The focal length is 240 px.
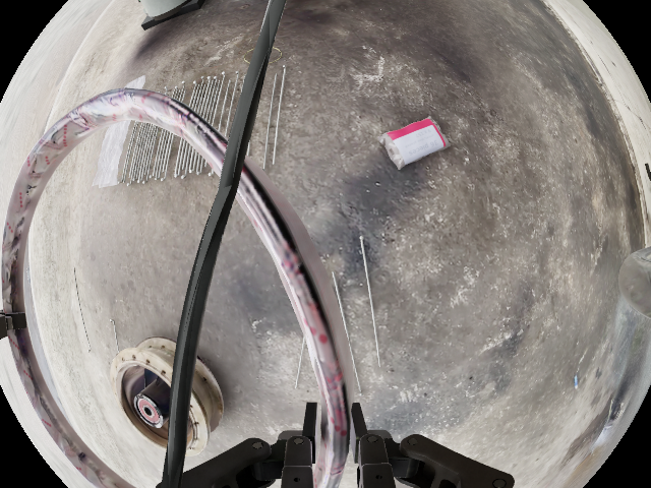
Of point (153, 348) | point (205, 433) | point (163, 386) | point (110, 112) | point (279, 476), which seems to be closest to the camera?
point (279, 476)

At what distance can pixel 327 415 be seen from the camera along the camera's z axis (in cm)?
10.6

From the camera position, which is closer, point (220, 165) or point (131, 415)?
point (220, 165)

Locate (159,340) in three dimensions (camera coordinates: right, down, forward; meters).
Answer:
(-0.217, 0.125, 0.250)

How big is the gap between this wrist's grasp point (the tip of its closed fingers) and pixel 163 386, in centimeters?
23.6

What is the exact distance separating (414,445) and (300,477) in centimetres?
5.3

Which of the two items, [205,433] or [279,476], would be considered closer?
[279,476]

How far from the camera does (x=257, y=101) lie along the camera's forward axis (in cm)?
5.1

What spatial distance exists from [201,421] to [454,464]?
250 millimetres

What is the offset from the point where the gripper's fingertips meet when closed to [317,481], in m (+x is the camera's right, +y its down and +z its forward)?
(-0.010, 0.043, -0.026)

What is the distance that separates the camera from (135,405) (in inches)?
7.36

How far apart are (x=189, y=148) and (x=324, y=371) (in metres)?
0.325

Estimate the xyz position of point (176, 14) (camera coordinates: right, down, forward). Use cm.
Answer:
(-33.9, -52.2, 30.2)

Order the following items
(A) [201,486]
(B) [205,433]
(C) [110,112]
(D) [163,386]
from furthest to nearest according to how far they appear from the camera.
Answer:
(D) [163,386] → (B) [205,433] → (C) [110,112] → (A) [201,486]

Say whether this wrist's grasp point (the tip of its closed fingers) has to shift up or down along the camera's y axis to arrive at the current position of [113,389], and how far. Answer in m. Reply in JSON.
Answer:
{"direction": "down", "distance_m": 0.088}

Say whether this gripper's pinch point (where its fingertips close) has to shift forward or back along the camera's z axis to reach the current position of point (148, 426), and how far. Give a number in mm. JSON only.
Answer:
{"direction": "forward", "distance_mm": 71}

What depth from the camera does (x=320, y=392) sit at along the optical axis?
0.112 meters

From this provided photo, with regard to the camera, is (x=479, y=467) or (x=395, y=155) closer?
(x=479, y=467)

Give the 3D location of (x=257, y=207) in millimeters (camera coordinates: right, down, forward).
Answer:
(-28, -15, 99)

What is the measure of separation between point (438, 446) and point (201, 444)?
264mm

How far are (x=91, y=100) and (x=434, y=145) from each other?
1.206 ft

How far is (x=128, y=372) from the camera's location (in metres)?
0.216

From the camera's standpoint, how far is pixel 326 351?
0.096 meters

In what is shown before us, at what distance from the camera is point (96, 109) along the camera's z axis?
0.372ft

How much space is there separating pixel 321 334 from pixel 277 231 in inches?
1.84

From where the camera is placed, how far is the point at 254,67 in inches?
1.81

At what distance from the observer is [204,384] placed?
241 mm
